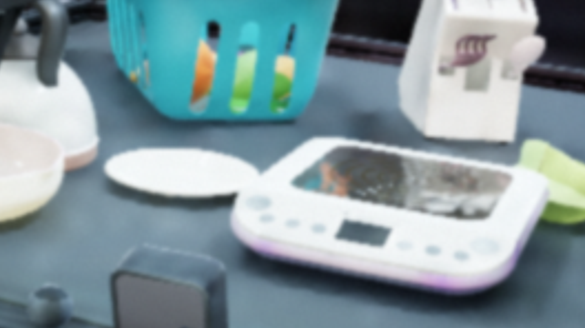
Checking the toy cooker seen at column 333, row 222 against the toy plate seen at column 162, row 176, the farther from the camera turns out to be the toy plate.
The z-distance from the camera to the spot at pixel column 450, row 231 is 711 mm.
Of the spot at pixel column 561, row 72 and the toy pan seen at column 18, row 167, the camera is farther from the spot at pixel column 561, row 72.
